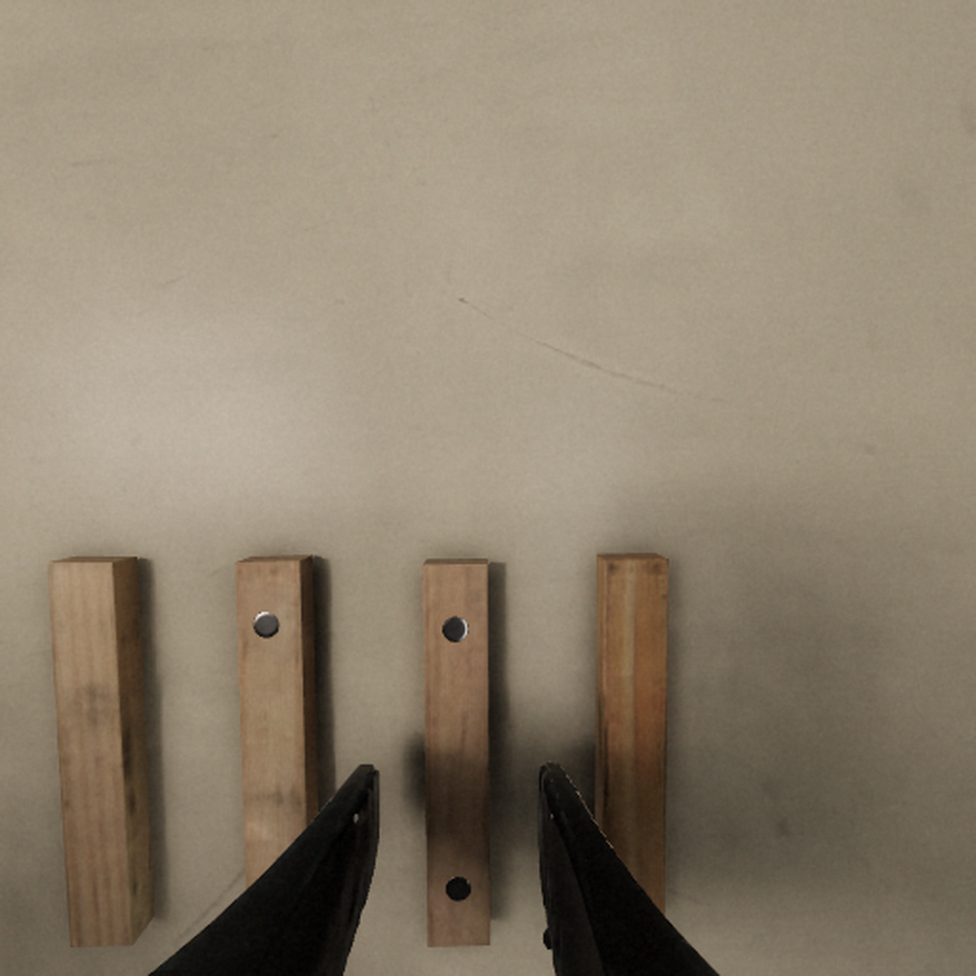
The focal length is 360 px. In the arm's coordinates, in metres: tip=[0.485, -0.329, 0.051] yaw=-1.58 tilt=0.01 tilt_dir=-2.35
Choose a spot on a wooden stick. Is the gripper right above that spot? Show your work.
Wooden stick: pixel (458, 717)
Spot straight below the gripper: (460, 776)
Gap right in the picture ≈ 0.000 m
Gap up in the picture ≈ 0.017 m
Picture right, in the arm's axes = (cos(yaw), sin(yaw)) = (cos(-1.58), sin(-1.58)) = (-0.009, -1.000)
Picture up, in the arm's axes = (-sin(yaw), cos(yaw)) = (1.000, -0.009)
Move = gap right × picture right + gap up × picture up = 0.000 × (-0.009, -1.000) + 0.017 × (1.000, -0.009) = (0.017, 0.000) m
Goal = tip + move = (0.485, -0.329) + (0.017, 0.000) = (0.502, -0.329) m
Length of the move = √(0.017² + 0.000²) = 0.017 m
Lined up (within 0.02 m)? 0.017 < 0.02, so yes
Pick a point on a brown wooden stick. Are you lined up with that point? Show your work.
Brown wooden stick: pixel (622, 715)
Spot straight below the gripper: (460, 776)
Gap right in the picture ≈ 0.045 m
Gap up in the picture ≈ 0.016 m
Picture right, in the arm's axes = (cos(yaw), sin(yaw)) = (cos(-1.58), sin(-1.58)) = (-0.009, -1.000)
Picture up, in the arm's axes = (-sin(yaw), cos(yaw)) = (1.000, -0.009)
Move = gap right × picture right + gap up × picture up = 0.045 × (-0.009, -1.000) + 0.016 × (1.000, -0.009) = (0.016, -0.045) m
Goal = tip + move = (0.485, -0.329) + (0.016, -0.045) = (0.501, -0.374) m
Length of the move = √(0.016² + (-0.045)²) = 0.048 m
Lined up (within 0.02 m)? 0.048 ≥ 0.02, so no
